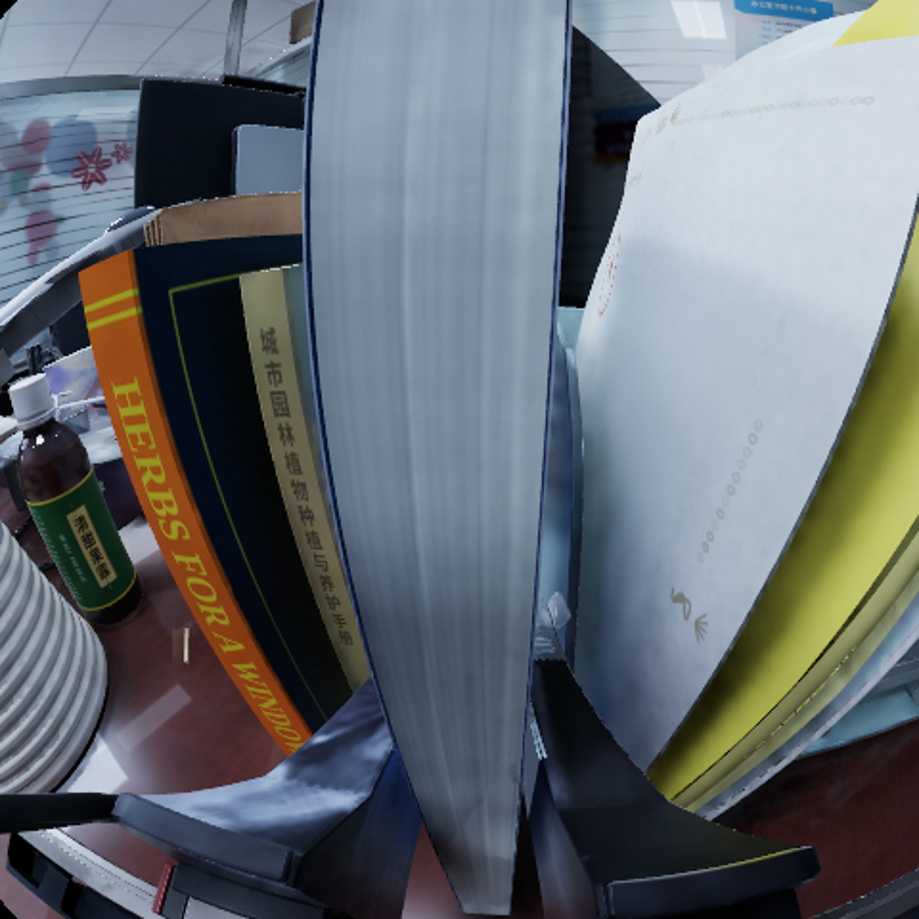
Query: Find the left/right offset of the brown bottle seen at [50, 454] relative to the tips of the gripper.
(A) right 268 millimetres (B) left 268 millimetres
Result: B
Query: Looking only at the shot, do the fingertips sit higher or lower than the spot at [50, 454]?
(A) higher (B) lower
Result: B
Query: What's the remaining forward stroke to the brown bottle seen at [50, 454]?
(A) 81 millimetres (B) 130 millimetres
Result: A
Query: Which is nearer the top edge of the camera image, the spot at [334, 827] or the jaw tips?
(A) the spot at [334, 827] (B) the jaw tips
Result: B
